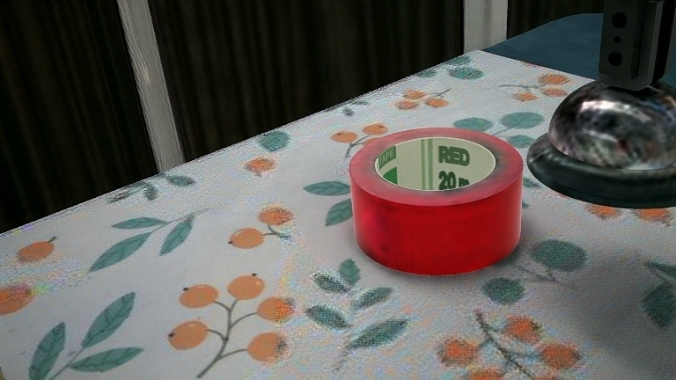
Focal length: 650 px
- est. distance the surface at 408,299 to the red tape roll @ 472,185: 7.0 cm.
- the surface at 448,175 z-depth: 41.5 cm.
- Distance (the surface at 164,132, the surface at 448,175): 68.7 cm.
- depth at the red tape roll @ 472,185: 34.8 cm.
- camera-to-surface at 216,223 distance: 42.3 cm.
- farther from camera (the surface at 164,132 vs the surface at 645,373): The surface at 164,132.
